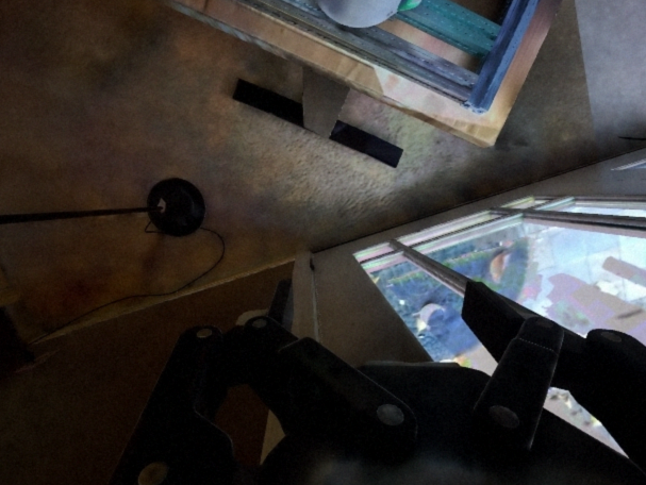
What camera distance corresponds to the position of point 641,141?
1.27m

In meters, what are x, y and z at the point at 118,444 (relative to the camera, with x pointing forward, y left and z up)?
(0.395, 0.267, -0.263)

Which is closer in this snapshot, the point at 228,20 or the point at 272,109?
the point at 228,20

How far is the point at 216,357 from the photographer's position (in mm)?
102

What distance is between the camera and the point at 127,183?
1.19 metres

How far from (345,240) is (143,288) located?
2.798 feet

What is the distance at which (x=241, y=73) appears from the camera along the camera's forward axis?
1150mm

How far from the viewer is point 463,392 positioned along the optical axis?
8.4 centimetres

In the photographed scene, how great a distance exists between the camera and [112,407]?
49.5 centimetres

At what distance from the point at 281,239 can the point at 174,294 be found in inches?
19.12

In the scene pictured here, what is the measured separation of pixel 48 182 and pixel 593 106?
84.12 inches

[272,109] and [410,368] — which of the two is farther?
[272,109]

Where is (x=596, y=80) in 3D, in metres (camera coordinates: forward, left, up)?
(1.224, -1.059, 0.627)

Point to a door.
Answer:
[617,167]

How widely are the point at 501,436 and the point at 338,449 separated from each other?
0.114 feet

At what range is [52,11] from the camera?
1085mm

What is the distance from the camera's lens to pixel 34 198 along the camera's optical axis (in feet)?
3.86

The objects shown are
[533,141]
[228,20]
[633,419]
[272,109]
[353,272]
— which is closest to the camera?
[633,419]

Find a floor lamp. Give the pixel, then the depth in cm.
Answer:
(165, 213), 116.9 cm
